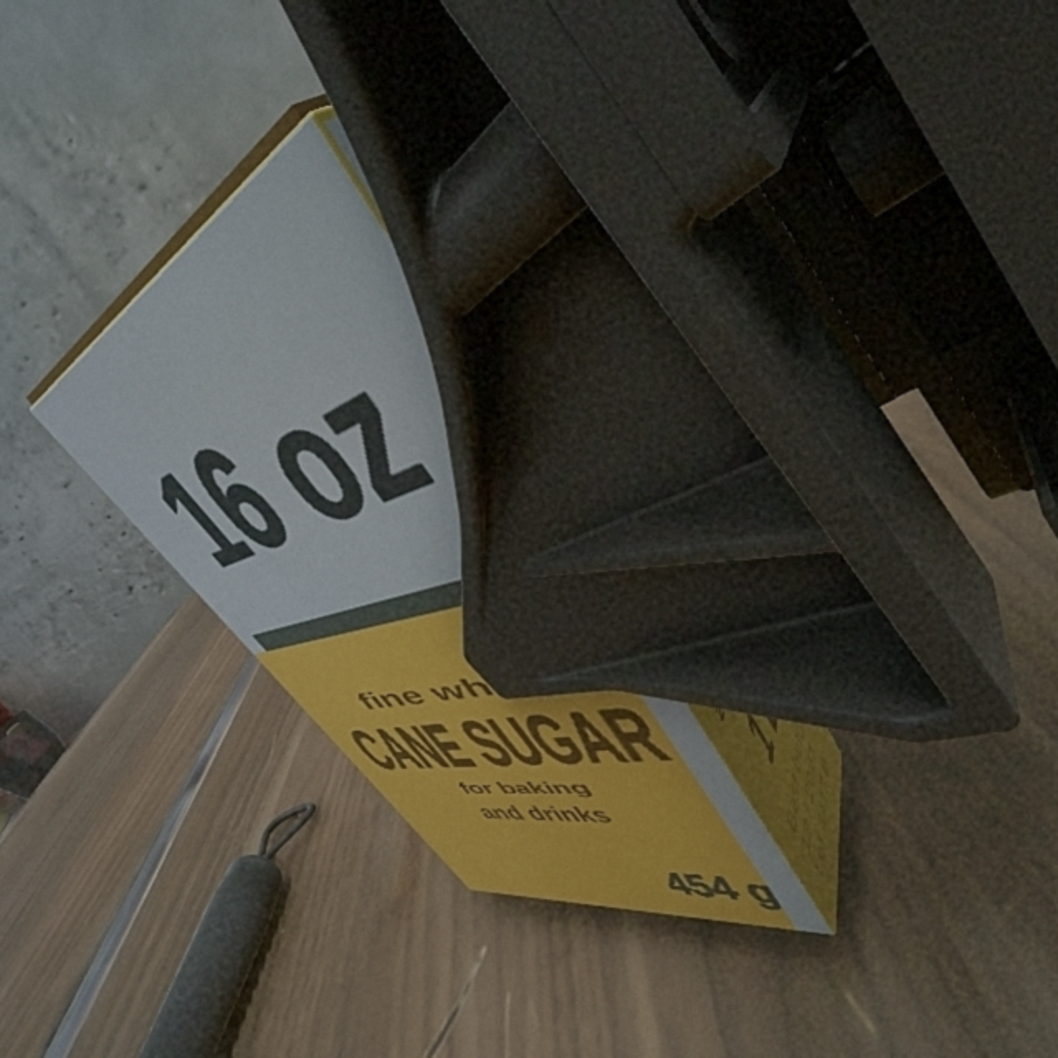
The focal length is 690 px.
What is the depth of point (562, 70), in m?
0.043
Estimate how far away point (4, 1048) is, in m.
0.307
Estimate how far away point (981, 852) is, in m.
0.147
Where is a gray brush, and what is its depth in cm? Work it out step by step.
Position in the image: (220, 926)
Endpoints: (201, 919), (260, 945)
Size in pixels = √((260 - 201)² + (945 - 919)²) = 64 px
Physical size ≈ 2.3 cm
Distance = focal length × physical size / size in pixels = 690 × 2.3 / 64 = 24.8 cm
